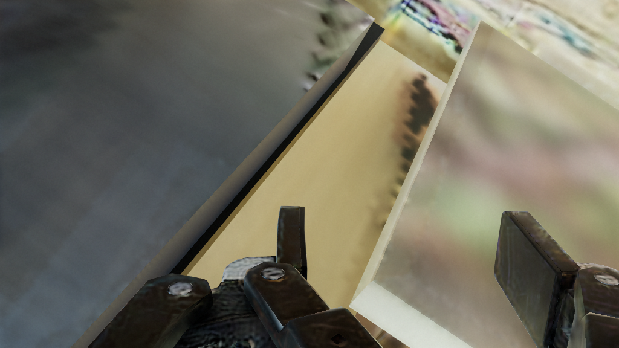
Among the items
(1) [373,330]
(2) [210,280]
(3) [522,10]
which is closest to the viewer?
(2) [210,280]

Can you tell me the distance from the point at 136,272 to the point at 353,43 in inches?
9.90

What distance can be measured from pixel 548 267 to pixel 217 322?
76mm

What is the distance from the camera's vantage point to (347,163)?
1.034ft

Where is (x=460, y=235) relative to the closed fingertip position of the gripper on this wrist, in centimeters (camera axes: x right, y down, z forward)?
(3.0, 0.5, 4.2)

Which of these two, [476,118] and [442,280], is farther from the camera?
[476,118]

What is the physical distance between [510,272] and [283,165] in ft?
0.505

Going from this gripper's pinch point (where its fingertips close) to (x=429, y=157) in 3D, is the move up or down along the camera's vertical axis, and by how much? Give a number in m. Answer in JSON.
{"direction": "up", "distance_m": 0.025}

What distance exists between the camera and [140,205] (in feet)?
0.701

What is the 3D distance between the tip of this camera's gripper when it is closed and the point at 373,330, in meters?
0.093

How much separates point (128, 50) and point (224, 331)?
0.201m

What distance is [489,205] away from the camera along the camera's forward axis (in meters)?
0.234

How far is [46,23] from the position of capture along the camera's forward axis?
0.264 meters

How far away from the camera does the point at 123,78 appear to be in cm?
26.0

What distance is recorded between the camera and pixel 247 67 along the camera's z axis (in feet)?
1.017

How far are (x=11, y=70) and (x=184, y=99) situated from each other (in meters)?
0.072

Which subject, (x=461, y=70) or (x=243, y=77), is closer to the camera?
(x=243, y=77)

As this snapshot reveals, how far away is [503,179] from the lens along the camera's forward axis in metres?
0.255

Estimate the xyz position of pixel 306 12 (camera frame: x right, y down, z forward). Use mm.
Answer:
(-2, -109, 387)

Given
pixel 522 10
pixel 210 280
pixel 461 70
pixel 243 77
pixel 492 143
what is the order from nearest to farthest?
1. pixel 210 280
2. pixel 492 143
3. pixel 243 77
4. pixel 461 70
5. pixel 522 10

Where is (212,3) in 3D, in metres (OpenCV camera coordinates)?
(-0.058, -0.102, 0.342)

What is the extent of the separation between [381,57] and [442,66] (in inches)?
5.74

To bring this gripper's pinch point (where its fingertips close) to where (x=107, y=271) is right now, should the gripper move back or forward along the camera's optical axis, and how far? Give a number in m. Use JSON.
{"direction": "forward", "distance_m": 0.019}

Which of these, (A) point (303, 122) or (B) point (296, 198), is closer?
(B) point (296, 198)

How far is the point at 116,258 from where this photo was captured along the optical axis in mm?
194

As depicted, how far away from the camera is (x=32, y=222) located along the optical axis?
7.48 inches

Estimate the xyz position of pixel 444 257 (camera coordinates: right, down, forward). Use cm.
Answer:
(4.7, 2.9, 19.8)
